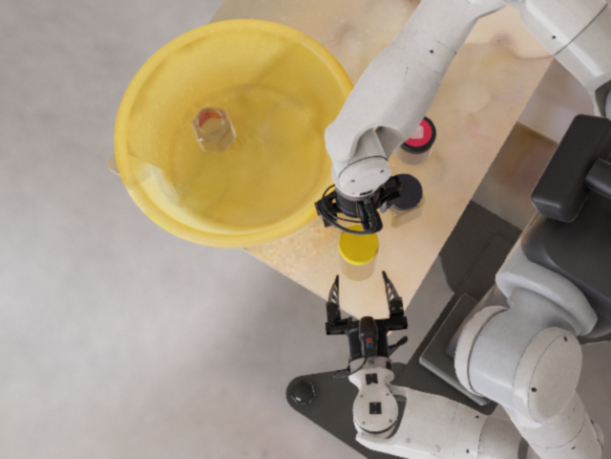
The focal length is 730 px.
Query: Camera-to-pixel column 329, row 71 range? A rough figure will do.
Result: 5 ft, roughly.
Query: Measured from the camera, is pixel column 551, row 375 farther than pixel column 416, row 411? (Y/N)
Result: N
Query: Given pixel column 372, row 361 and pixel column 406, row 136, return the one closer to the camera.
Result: The closer one is pixel column 406, row 136.
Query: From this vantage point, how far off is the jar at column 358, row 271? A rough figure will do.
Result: The camera is 4 ft from the jar at column 358, row 271.
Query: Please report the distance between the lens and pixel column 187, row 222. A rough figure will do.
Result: Approximately 5 ft.
